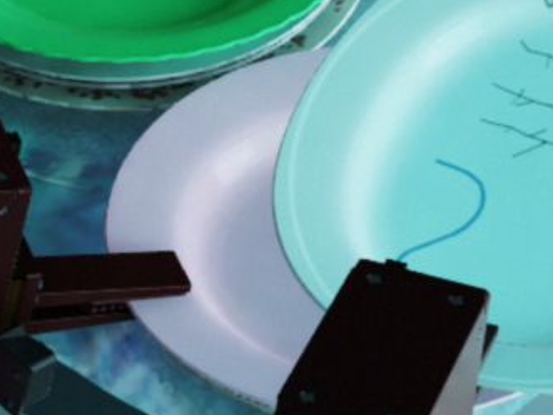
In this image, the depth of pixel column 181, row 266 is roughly 1167 mm.
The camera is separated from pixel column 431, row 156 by 1069 mm.
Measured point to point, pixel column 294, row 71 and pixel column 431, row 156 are 205 mm apart.
